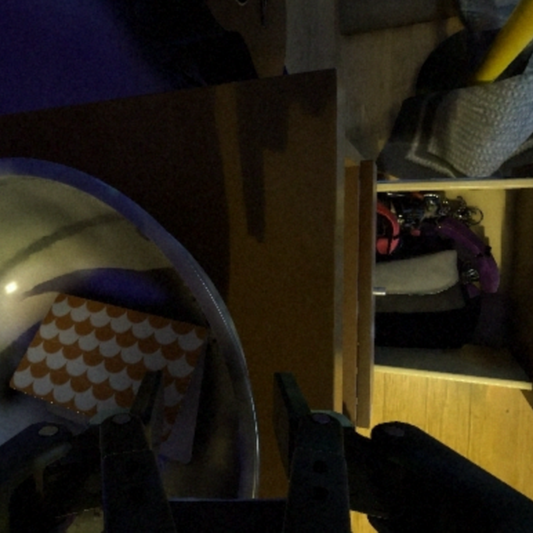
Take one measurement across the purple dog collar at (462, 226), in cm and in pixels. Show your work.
Actual size ≈ 14.3 cm
Opposite edges: (443, 201), (498, 271)
Size in pixels = √((498 − 443)² + (271 − 201)²) = 89 px
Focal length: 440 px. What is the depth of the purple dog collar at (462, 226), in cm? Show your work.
Distance from the camera = focal length × actual size ÷ size in pixels = 440 × 14.3 ÷ 89 = 70.7 cm
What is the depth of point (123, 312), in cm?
22.8
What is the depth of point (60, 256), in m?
0.236
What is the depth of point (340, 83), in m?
0.194
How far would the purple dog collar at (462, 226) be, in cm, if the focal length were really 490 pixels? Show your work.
Distance from the camera = focal length × actual size ÷ size in pixels = 490 × 14.3 ÷ 89 = 78.7 cm
